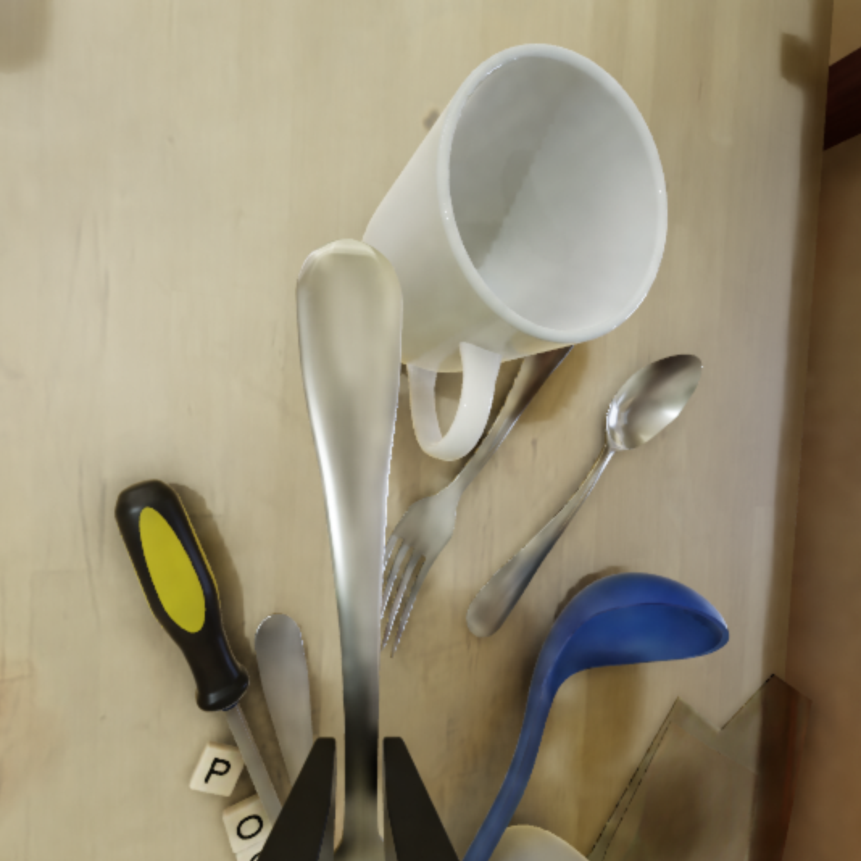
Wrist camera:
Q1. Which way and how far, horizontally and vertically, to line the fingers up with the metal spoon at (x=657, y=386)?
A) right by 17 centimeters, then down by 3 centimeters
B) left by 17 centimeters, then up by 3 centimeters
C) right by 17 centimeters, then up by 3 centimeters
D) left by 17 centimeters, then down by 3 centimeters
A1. C

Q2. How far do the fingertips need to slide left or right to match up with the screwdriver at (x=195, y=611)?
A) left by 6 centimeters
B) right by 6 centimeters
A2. A

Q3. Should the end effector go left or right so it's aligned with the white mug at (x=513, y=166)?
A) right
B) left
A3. A

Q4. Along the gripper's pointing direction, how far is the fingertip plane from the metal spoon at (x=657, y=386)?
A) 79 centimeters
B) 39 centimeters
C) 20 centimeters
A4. C

